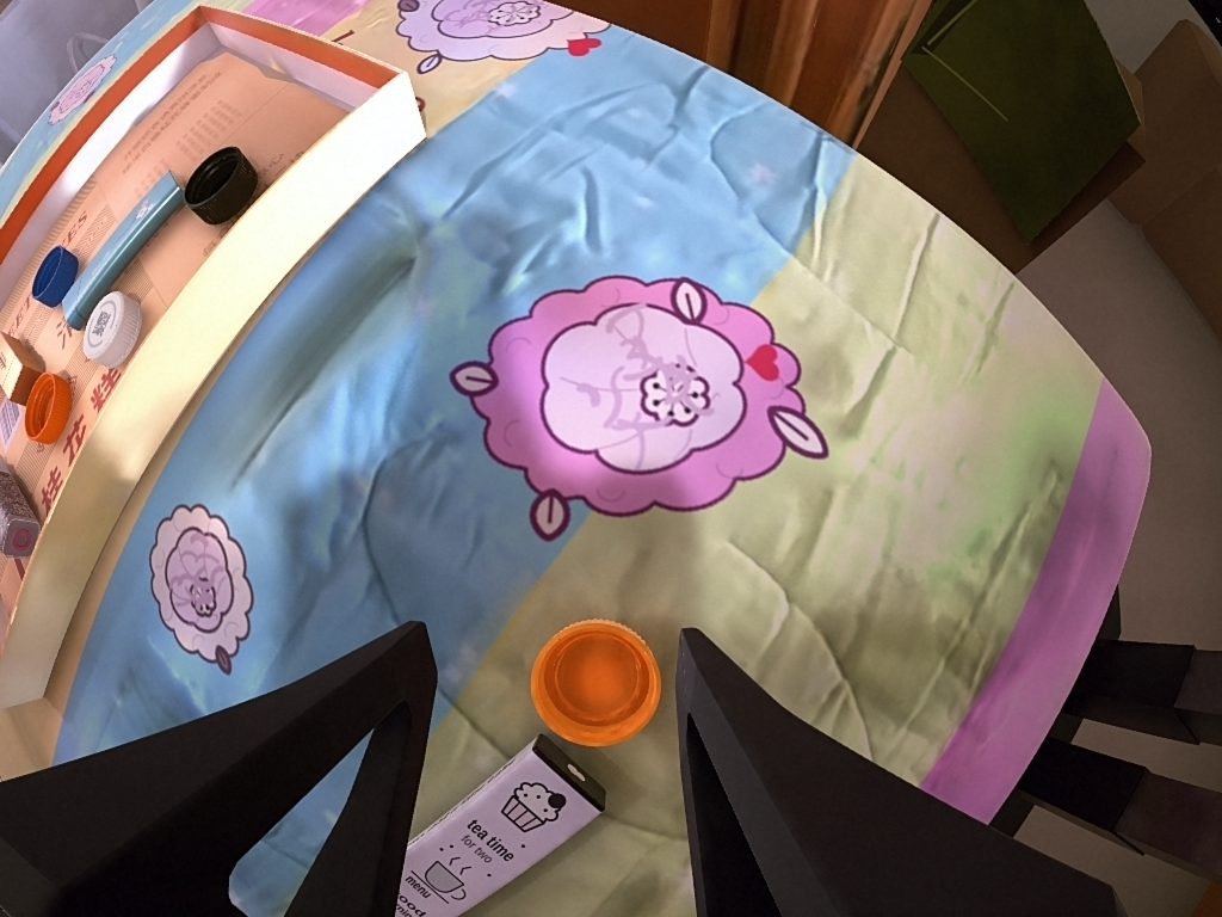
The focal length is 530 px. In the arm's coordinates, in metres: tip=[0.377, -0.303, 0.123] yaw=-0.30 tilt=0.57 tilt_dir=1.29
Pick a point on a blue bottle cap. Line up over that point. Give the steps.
Blue bottle cap: at (54, 266)
Where the gripper would land: (567, 633)
Offset right in the image ≈ -0.284 m
Offset up in the image ≈ 0.147 m
Image right, in the arm's axes = (cos(yaw), sin(yaw)) = (cos(-0.30), sin(-0.30)) = (0.955, -0.296)
Image up, in the arm's axes = (-sin(yaw), cos(yaw)) = (0.296, 0.955)
Move = offset right · image right + offset up · image up = -0.284 · (0.955, -0.296) + 0.147 · (0.296, 0.955) = (-0.228, 0.224) m
Target = tip + move = (0.377, -0.303) + (-0.228, 0.224) = (0.149, -0.079) m
Length of the move = √((-0.228)² + 0.224²) = 0.320 m
Lined up already (within 0.02 m)? 0.320 ≥ 0.02, so no
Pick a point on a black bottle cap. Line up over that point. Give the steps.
Black bottle cap: at (218, 173)
Where the gripper would land: (567, 633)
Offset right in the image ≈ -0.153 m
Offset up in the image ≈ 0.164 m
Image right, in the arm's axes = (cos(yaw), sin(yaw)) = (cos(-0.30), sin(-0.30)) = (0.955, -0.296)
Image up, in the arm's axes = (-sin(yaw), cos(yaw)) = (0.296, 0.955)
Move = offset right · image right + offset up · image up = -0.153 · (0.955, -0.296) + 0.164 · (0.296, 0.955) = (-0.098, 0.202) m
Target = tip + move = (0.377, -0.303) + (-0.098, 0.202) = (0.279, -0.101) m
Length of the move = √((-0.098)² + 0.202²) = 0.225 m
Lined up already (within 0.02 m)? 0.225 ≥ 0.02, so no
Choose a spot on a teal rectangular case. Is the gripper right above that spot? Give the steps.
Teal rectangular case: at (166, 190)
Where the gripper would land: (567, 633)
Offset right in the image ≈ -0.181 m
Offset up in the image ≈ 0.160 m
Image right, in the arm's axes = (cos(yaw), sin(yaw)) = (cos(-0.30), sin(-0.30)) = (0.955, -0.296)
Image up, in the arm's axes = (-sin(yaw), cos(yaw)) = (0.296, 0.955)
Move = offset right · image right + offset up · image up = -0.181 · (0.955, -0.296) + 0.160 · (0.296, 0.955) = (-0.125, 0.206) m
Target = tip + move = (0.377, -0.303) + (-0.125, 0.206) = (0.252, -0.097) m
Length of the move = √((-0.125)² + 0.206²) = 0.241 m
Lined up (within 0.02 m)? 0.241 ≥ 0.02, so no
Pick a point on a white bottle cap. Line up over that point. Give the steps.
White bottle cap: at (113, 322)
Where the gripper would land: (567, 633)
Offset right in the image ≈ -0.182 m
Offset up in the image ≈ 0.095 m
Image right, in the arm's axes = (cos(yaw), sin(yaw)) = (cos(-0.30), sin(-0.30)) = (0.955, -0.296)
Image up, in the arm's axes = (-sin(yaw), cos(yaw)) = (0.296, 0.955)
Move = offset right · image right + offset up · image up = -0.182 · (0.955, -0.296) + 0.095 · (0.296, 0.955) = (-0.146, 0.145) m
Target = tip + move = (0.377, -0.303) + (-0.146, 0.145) = (0.231, -0.158) m
Length of the move = √((-0.146)² + 0.145²) = 0.206 m
Lined up already (within 0.02 m)? 0.206 ≥ 0.02, so no
